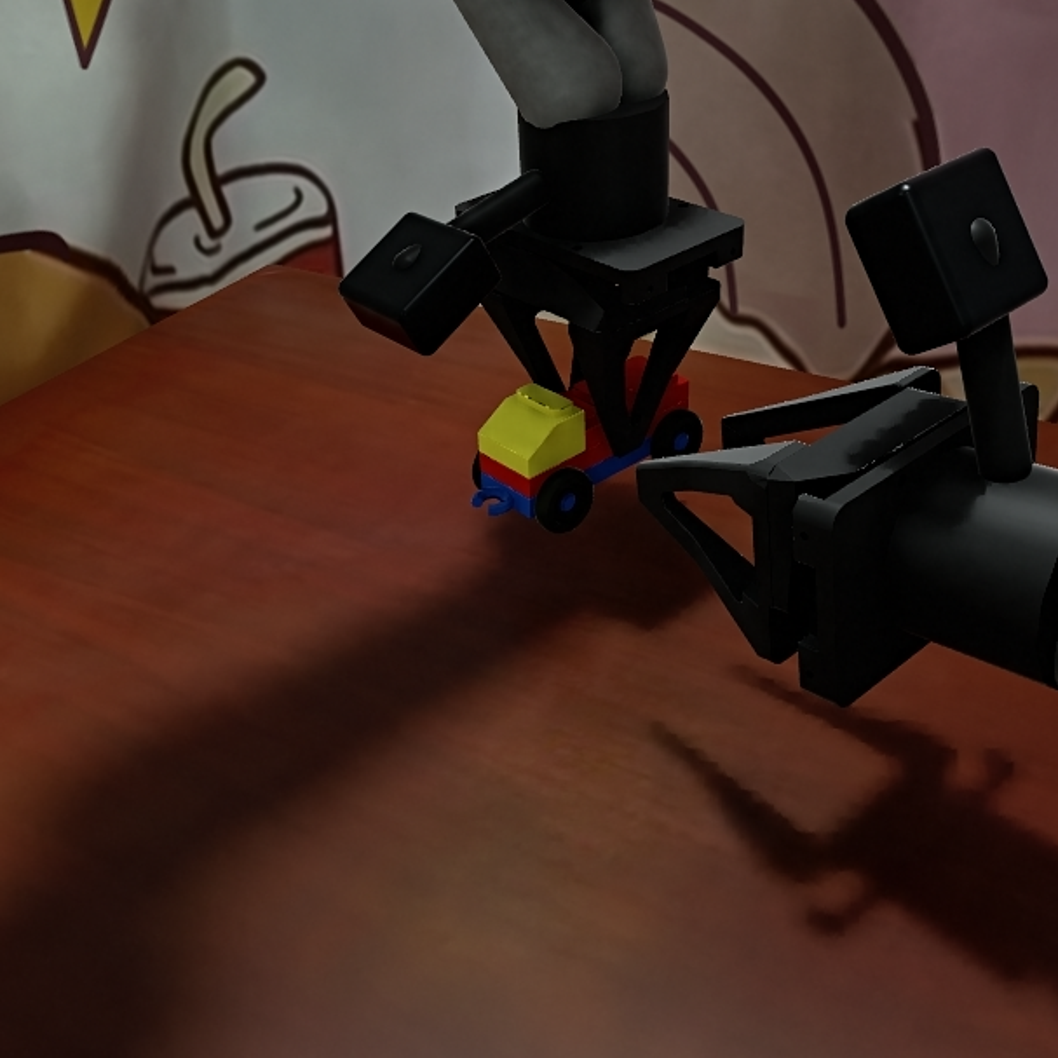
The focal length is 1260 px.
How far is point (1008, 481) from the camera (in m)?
0.335
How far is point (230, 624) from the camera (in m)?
0.546
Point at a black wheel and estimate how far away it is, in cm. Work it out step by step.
Location: (569, 476)
Endpoints: (548, 531), (579, 469)
Span in pixels = √((579 - 548)² + (531 - 469)²) = 69 px
Real span ≈ 2.8 cm
Distance from the camera = focal length × real span / span in pixels = 1260 × 2.8 / 69 = 51.1 cm
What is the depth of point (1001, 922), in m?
0.393
